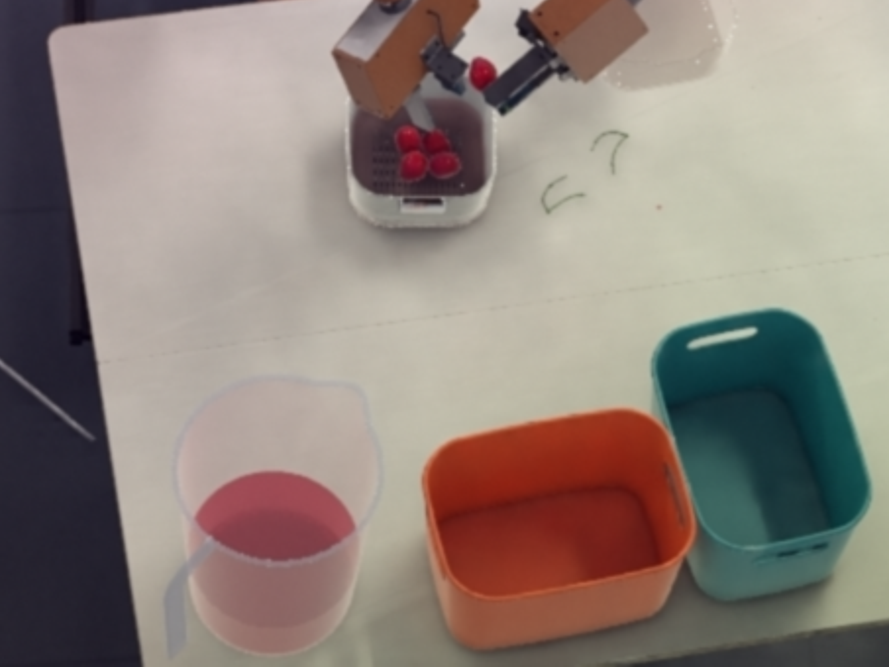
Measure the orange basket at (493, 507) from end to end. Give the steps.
True span ≈ 25.9 cm
Edges: (427, 552), (690, 500)
Span in the image = √((690 − 427)² + (552 − 500)²) = 268 px
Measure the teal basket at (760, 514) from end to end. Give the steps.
True span ≈ 27.4 cm
Edges: (726, 316), (796, 586)
Span in the image = √((796 − 726)² + (586 − 316)²) = 279 px
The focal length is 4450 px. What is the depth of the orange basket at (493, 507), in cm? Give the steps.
Distance from the camera = focal length × true span ÷ span in the image = 4450 × 25.9 ÷ 268 = 430.1 cm
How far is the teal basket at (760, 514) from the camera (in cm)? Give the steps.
Distance from the camera = focal length × true span ÷ span in the image = 4450 × 27.4 ÷ 279 = 437.0 cm
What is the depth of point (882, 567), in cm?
443.1
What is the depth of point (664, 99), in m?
4.67
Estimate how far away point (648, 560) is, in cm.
441.4
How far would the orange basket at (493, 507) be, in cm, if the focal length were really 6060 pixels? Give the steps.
Distance from the camera = focal length × true span ÷ span in the image = 6060 × 25.9 ÷ 268 = 585.6 cm
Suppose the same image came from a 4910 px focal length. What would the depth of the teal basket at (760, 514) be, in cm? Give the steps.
Distance from the camera = focal length × true span ÷ span in the image = 4910 × 27.4 ÷ 279 = 482.2 cm
